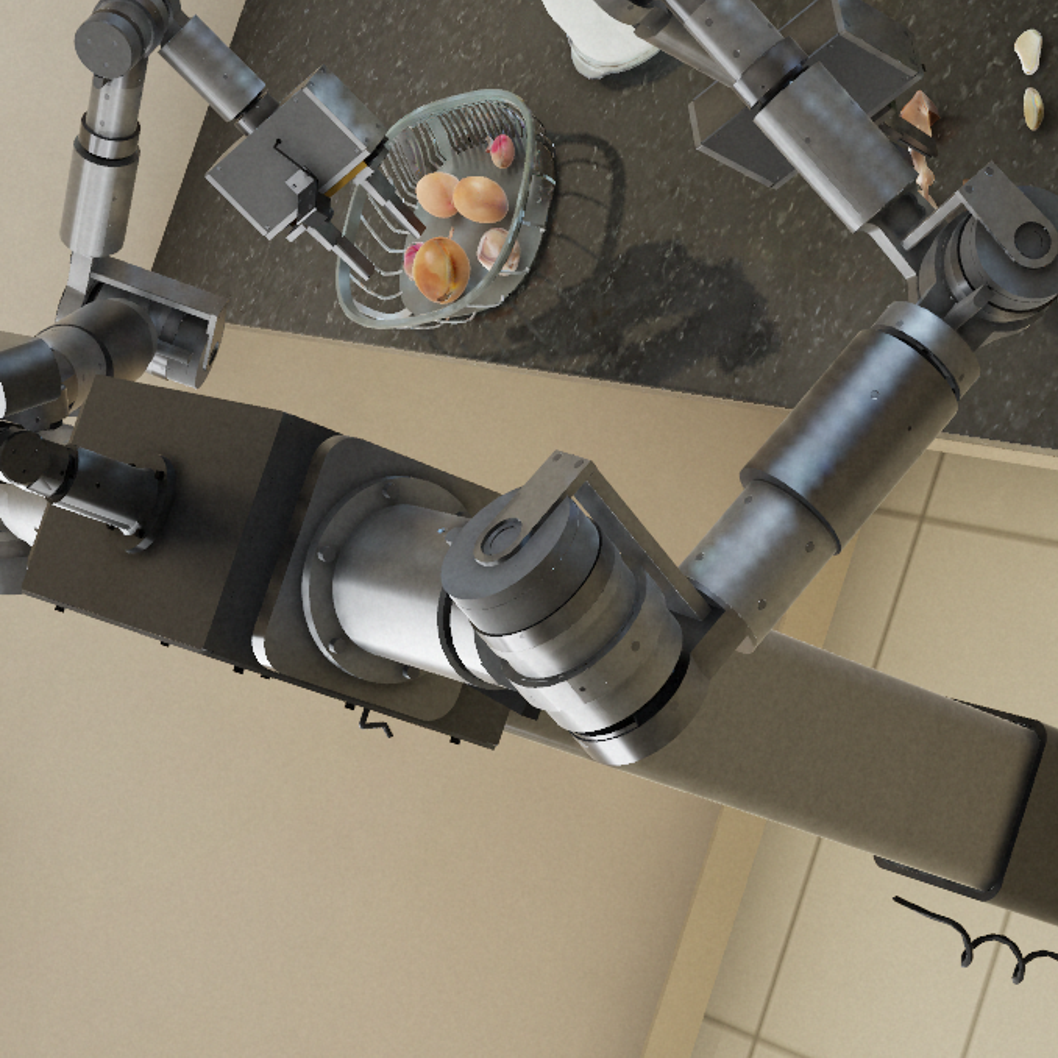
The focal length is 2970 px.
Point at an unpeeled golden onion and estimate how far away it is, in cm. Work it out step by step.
Pixel: (443, 258)
Edges: (427, 242), (456, 299)
Size in pixels = √((456 − 427)² + (299 − 242)²) = 64 px
Actual size ≈ 5.8 cm
Distance from the camera = focal length × actual size / size in pixels = 2970 × 5.8 / 64 = 269.2 cm
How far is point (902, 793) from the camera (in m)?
2.43
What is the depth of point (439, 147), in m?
2.82
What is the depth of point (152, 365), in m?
2.75
